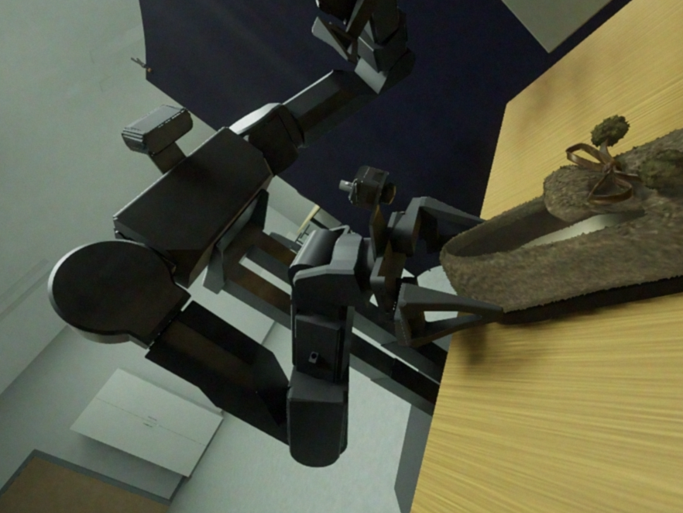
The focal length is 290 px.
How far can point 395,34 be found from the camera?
57.4 cm

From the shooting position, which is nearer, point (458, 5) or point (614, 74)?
point (614, 74)

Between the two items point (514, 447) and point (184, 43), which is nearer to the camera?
point (514, 447)

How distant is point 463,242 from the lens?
0.905 feet

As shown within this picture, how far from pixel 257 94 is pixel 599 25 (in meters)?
1.266

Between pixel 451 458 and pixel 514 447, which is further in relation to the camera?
pixel 451 458

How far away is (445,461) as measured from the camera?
0.234 m

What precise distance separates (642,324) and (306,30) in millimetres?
1293

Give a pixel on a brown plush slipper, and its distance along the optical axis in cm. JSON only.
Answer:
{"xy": [618, 234], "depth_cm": 17.1}

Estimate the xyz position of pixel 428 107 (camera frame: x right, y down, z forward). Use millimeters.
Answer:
(329, -557, 1103)

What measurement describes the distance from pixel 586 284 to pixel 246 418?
0.455 m

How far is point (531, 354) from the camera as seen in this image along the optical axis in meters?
0.229

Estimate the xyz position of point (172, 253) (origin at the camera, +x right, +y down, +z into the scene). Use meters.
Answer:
(-0.236, -0.002, 0.399)

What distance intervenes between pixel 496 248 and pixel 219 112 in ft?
5.778

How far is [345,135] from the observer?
1.371m

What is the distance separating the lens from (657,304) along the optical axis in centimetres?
18.2

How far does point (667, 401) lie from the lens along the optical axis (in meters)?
0.151

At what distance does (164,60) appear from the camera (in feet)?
4.929
